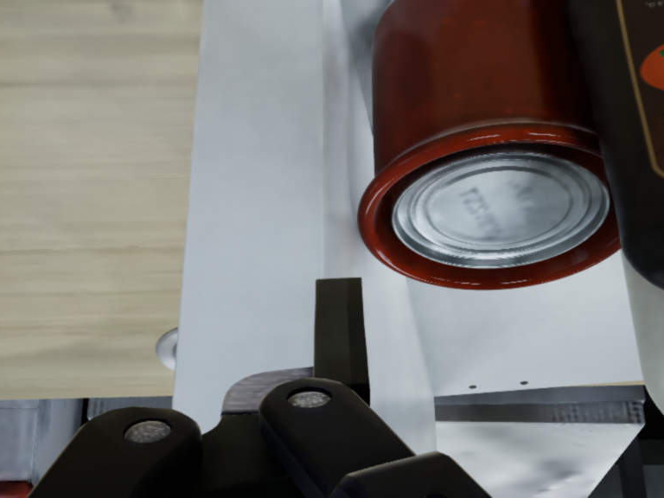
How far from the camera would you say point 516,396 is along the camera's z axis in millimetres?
915

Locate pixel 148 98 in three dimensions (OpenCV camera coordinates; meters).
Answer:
(-0.081, -0.066, 0.460)

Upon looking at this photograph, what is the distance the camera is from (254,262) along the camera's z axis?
0.27 metres

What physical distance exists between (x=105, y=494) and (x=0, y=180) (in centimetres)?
43.6

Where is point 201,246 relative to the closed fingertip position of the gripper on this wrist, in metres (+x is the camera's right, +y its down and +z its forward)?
(-0.067, -0.012, 0.099)

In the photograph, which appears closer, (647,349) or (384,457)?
(384,457)

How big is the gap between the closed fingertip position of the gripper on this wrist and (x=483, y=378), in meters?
0.47

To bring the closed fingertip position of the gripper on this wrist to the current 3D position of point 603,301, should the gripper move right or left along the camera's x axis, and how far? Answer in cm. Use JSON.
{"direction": "right", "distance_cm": 11.0}

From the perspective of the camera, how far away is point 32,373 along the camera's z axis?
71.3 cm

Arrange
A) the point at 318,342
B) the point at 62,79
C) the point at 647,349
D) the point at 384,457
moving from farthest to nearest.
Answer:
the point at 62,79
the point at 647,349
the point at 318,342
the point at 384,457

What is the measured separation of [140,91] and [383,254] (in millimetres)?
165

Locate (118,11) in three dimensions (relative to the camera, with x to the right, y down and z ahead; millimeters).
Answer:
(-84, -94, 413)

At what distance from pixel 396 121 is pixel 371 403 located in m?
0.09

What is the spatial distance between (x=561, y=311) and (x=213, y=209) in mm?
322

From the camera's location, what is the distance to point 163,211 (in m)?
0.54

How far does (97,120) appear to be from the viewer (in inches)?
18.63

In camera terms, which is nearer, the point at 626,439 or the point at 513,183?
the point at 513,183

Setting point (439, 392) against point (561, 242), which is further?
point (439, 392)

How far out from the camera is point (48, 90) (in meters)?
0.46

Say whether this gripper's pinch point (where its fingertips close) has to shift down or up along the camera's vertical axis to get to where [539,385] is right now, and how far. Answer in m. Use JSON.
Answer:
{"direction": "down", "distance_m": 0.073}

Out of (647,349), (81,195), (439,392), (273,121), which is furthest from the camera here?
(439,392)

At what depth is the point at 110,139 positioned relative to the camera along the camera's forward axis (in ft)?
1.59

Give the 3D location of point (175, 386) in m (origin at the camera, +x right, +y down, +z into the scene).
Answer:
(-0.038, 0.033, 0.251)

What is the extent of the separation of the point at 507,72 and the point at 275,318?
0.11 m

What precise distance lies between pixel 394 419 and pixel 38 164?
0.22 metres

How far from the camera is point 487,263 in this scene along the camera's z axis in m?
0.36

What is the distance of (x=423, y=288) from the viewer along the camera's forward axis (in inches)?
20.89
